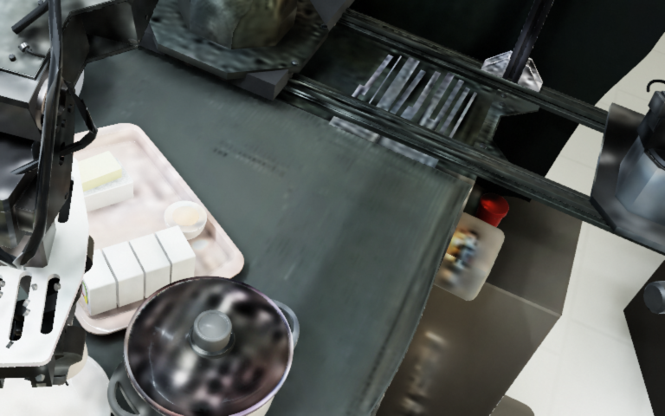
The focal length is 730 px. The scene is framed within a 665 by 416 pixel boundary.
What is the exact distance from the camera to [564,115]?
0.909 m

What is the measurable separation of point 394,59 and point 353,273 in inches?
14.14

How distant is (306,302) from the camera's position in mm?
644

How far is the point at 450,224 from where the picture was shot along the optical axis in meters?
0.744

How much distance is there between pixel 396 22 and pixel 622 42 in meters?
0.292

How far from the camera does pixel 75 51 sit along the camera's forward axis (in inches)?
13.84

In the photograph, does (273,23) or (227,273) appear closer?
(227,273)

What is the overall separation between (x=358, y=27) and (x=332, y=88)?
160mm

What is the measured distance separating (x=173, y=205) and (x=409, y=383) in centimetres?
65.3

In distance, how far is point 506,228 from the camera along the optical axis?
104.6cm

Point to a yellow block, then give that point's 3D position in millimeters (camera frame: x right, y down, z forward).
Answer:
[108,172], at (-201, -32, 655)

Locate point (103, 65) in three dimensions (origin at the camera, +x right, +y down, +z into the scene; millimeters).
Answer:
(-254, -158, 811)

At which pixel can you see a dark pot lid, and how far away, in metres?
(224,339), 0.504 metres

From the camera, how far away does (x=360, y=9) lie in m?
1.028

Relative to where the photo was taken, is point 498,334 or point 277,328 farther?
point 498,334

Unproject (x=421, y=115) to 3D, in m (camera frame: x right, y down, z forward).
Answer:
(0.104, -0.108, 0.859)

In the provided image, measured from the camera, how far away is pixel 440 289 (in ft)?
3.316

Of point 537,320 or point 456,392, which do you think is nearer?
point 537,320

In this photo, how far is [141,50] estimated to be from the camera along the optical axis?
2.761ft
